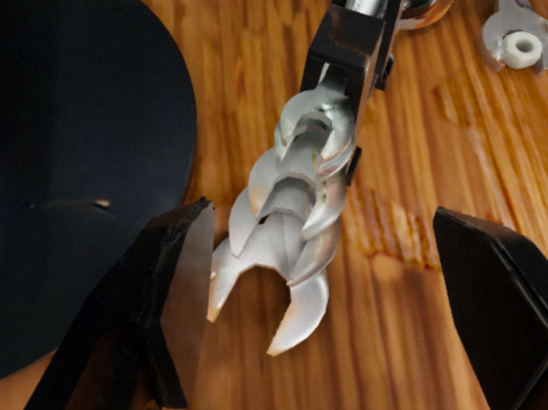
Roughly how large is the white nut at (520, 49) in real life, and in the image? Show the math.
Actual size ≈ 1.6 cm
Endpoints: (503, 51), (541, 47)
Size in pixels = sqrt((541 - 503)^2 + (51 - 47)^2) = 38 px
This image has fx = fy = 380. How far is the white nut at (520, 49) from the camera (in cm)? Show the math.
Distance from the camera = focal length * actual size / size in pixels = 380 * 1.6 / 38 = 16.0 cm
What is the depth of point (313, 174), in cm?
12.2
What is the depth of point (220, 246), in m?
0.139
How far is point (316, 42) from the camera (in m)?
0.093
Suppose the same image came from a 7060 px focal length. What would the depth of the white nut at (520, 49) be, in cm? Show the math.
Distance from the camera = focal length * actual size / size in pixels = 7060 * 1.6 / 38 = 297.3 cm
